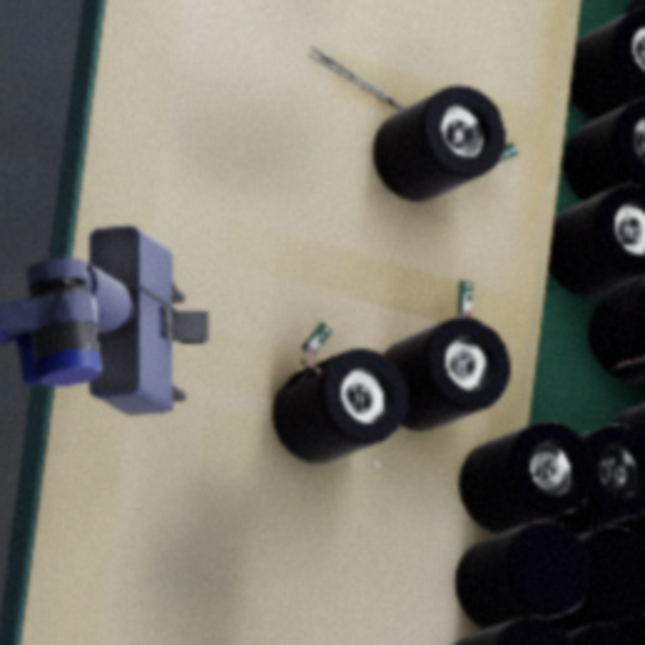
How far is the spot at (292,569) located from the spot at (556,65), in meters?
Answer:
Around 0.59 meters
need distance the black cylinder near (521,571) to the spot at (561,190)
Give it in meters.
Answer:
Around 0.45 meters
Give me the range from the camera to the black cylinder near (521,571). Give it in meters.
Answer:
Around 4.58 meters
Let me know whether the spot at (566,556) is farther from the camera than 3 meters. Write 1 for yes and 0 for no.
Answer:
1
